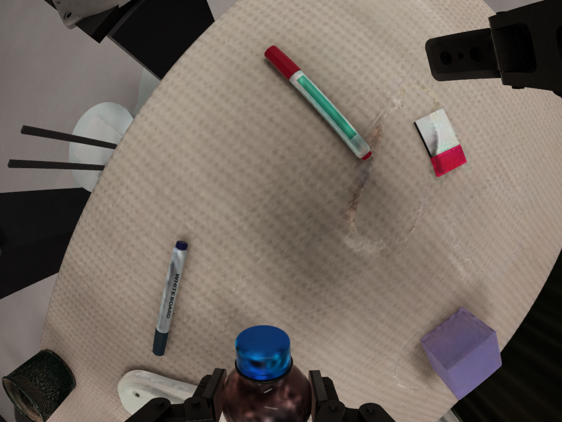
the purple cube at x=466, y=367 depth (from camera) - 8.1 in
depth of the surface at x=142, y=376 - 10.3 in
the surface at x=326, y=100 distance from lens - 9.1 in
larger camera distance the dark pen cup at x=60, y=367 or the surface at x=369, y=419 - the dark pen cup at x=60, y=367
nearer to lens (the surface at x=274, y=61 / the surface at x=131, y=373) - the surface at x=274, y=61
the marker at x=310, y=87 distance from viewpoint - 9.0 in
